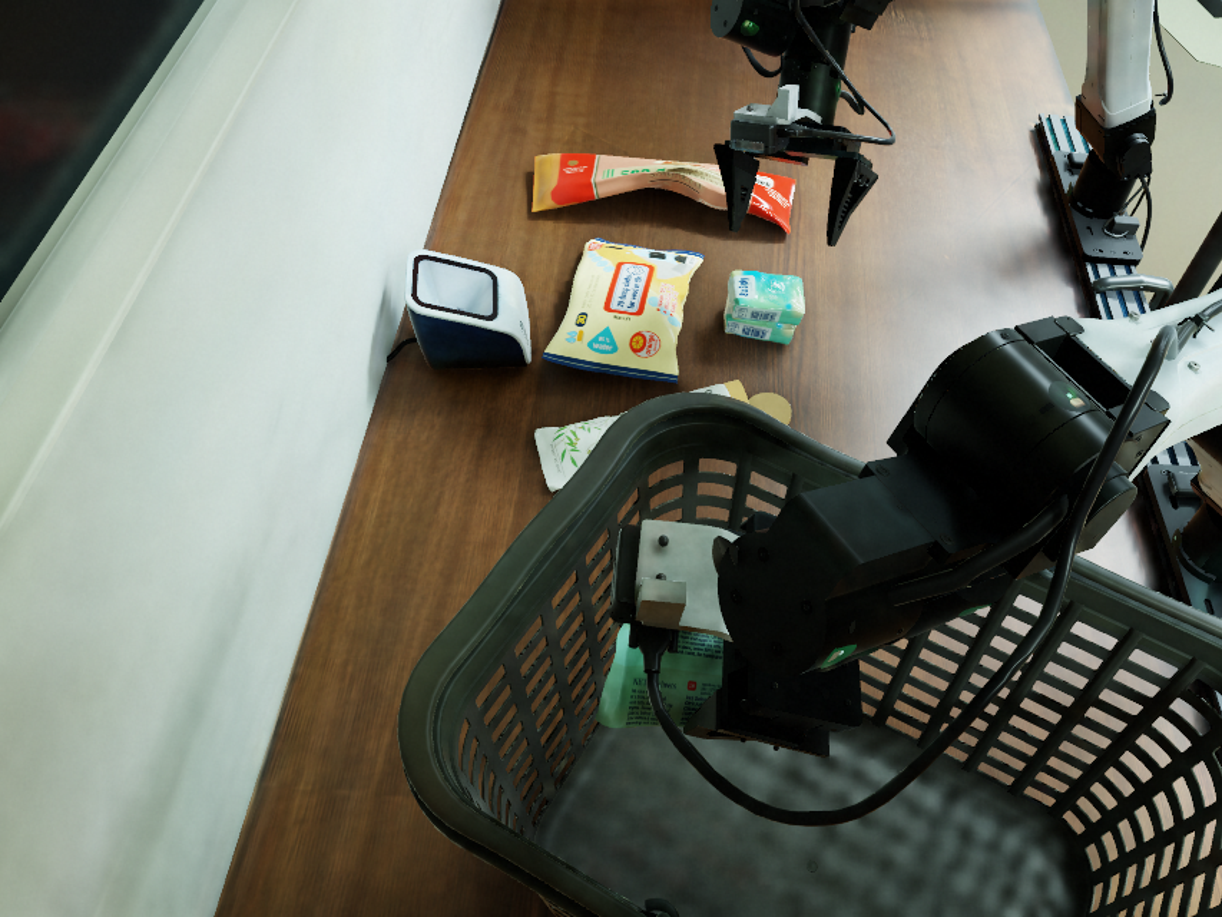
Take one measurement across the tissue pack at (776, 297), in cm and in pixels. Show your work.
Physical size ≈ 7.7 cm
Edges: (727, 293), (803, 300)
Size in pixels = √((803 - 727)² + (300 - 293)²) = 76 px
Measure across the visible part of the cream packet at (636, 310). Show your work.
Physical size ≈ 11.7 cm
Edges: (570, 296), (681, 320)
Size in pixels = √((681 - 570)² + (320 - 296)²) = 114 px
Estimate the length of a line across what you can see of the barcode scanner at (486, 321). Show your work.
Physical size ≈ 12.4 cm
Edges: (407, 306), (529, 330)
Size in pixels = √((529 - 407)² + (330 - 306)²) = 124 px
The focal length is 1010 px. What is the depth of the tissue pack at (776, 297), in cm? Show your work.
Distance = focal length × physical size / size in pixels = 1010 × 7.7 / 76 = 102.3 cm
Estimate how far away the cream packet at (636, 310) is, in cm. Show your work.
Distance = focal length × physical size / size in pixels = 1010 × 11.7 / 114 = 103.7 cm
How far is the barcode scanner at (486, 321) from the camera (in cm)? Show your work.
Distance = focal length × physical size / size in pixels = 1010 × 12.4 / 124 = 101.0 cm
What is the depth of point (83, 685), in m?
0.50
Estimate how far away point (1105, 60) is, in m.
1.02
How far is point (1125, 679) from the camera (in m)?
0.85
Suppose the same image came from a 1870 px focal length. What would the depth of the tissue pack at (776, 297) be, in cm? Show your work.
Distance = focal length × physical size / size in pixels = 1870 × 7.7 / 76 = 189.5 cm
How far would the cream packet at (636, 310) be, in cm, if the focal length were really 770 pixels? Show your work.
Distance = focal length × physical size / size in pixels = 770 × 11.7 / 114 = 79.0 cm
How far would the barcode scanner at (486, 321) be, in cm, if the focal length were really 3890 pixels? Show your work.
Distance = focal length × physical size / size in pixels = 3890 × 12.4 / 124 = 389.0 cm
